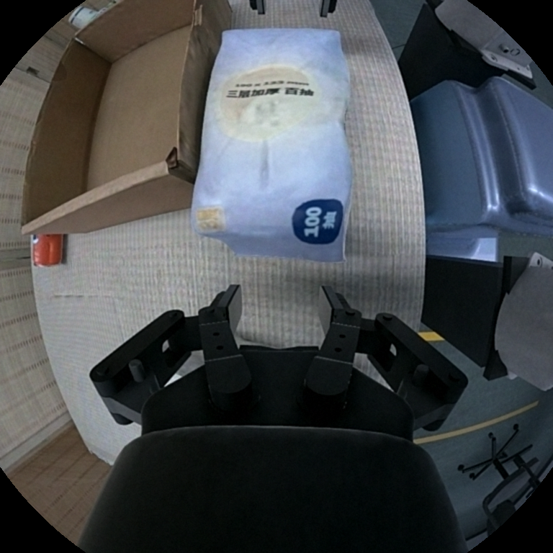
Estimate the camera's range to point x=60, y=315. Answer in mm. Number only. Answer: 304
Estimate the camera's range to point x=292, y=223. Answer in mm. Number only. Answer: 127
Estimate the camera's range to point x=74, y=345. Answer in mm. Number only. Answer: 306
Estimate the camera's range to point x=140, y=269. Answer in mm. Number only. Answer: 259
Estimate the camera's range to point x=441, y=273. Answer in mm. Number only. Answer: 350
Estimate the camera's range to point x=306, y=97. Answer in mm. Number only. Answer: 116
